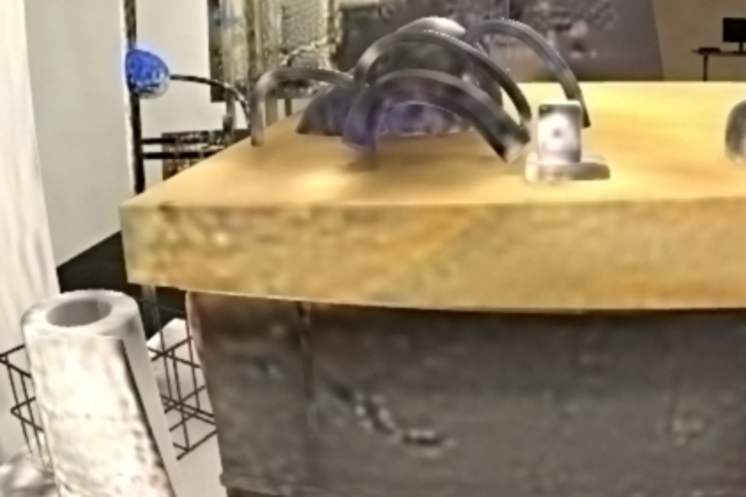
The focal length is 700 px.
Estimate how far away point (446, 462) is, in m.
0.26
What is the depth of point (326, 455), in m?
0.27
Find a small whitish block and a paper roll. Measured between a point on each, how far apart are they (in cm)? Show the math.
Small whitish block: at (545, 165), depth: about 23.7 cm
Paper roll: at (106, 407), depth: about 31.5 cm
Gap in the image plane: about 22.8 cm
Depth gap = 31.5 - 23.7 = 7.8 cm
Straight-line distance = sqrt(gap in the image plane^2 + depth gap^2) = sqrt(22.8^2 + 7.8^2) = 24.1 cm
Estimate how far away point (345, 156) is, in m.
0.30
